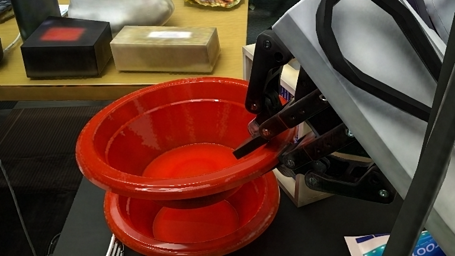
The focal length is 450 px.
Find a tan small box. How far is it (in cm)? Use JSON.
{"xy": [190, 47], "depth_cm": 70.5}
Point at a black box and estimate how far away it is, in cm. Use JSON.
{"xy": [53, 37], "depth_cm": 72.9}
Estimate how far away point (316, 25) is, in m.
0.143
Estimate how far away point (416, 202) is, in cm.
7.1
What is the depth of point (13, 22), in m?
0.961
